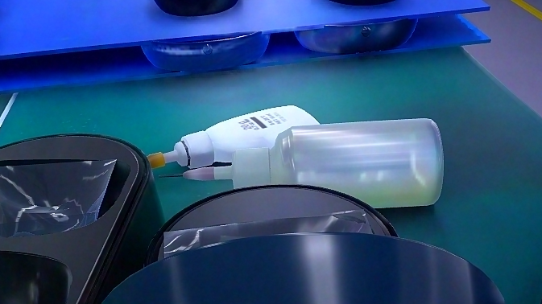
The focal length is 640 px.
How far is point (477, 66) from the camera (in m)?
0.450
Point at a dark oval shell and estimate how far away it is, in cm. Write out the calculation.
Position in the image: (378, 36)
Edge pixels: (300, 42), (413, 32)
Apparent size = √((413 − 300)² + (42 − 32)²) = 113 px
Real size ≈ 8.4 cm
Distance = focal length × real size / apparent size = 640 × 8.4 / 113 = 47.6 cm
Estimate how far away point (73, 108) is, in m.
0.417
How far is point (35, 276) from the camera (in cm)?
21.9
